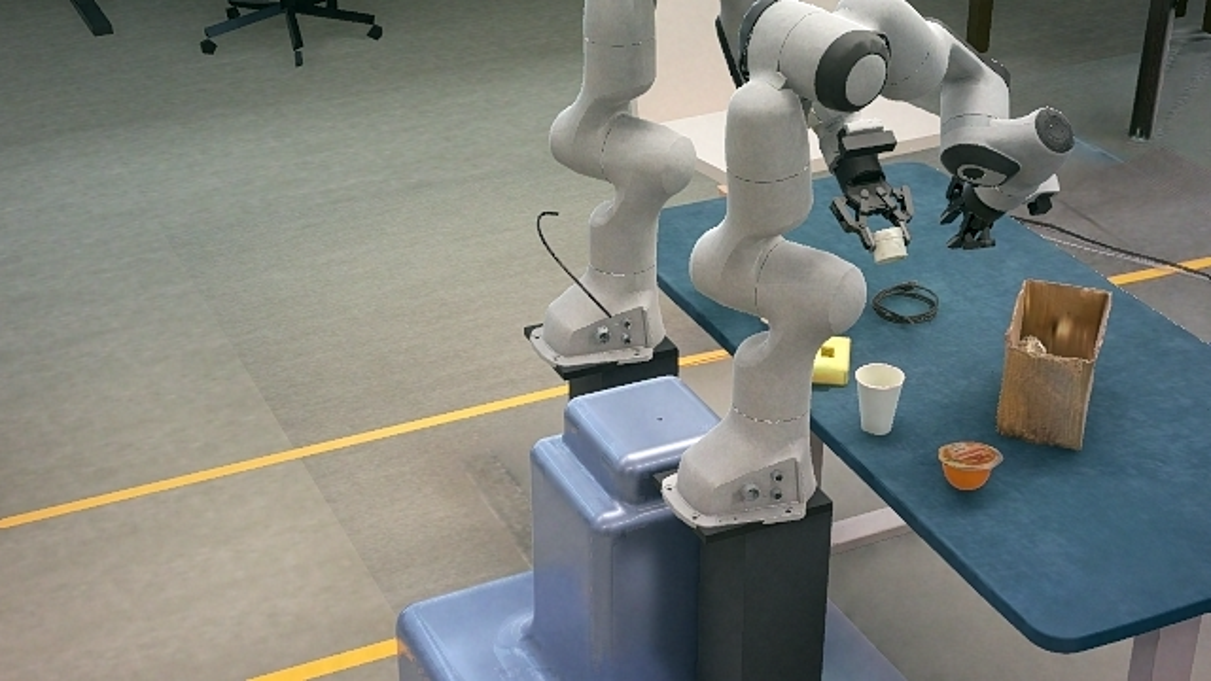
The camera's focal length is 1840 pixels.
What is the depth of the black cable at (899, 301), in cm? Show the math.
True span ~ 11.3 cm
Edge pixels: (872, 301), (938, 301)
Span in pixels = 938 - 872 = 66 px
Depth = focal length * true span / span in pixels = 1840 * 11.3 / 66 = 315.0 cm
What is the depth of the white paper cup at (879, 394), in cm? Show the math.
True span ~ 10.9 cm
Edge pixels: (879, 363), (879, 434)
Span in pixels = 434 - 363 = 71 px
Depth = focal length * true span / span in pixels = 1840 * 10.9 / 71 = 282.5 cm
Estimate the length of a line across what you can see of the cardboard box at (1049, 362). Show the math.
True span ~ 12.9 cm
Edge pixels: (1004, 353), (1093, 371)
Span in pixels = sqrt((1093 - 1004)**2 + (371 - 353)**2) = 91 px
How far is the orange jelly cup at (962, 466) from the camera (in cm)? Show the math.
True span ~ 7.5 cm
Edge pixels: (942, 466), (994, 466)
Span in pixels = 994 - 942 = 52 px
Depth = focal length * true span / span in pixels = 1840 * 7.5 / 52 = 265.4 cm
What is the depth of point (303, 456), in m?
4.154
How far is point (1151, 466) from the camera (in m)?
2.714
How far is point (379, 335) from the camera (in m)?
4.656
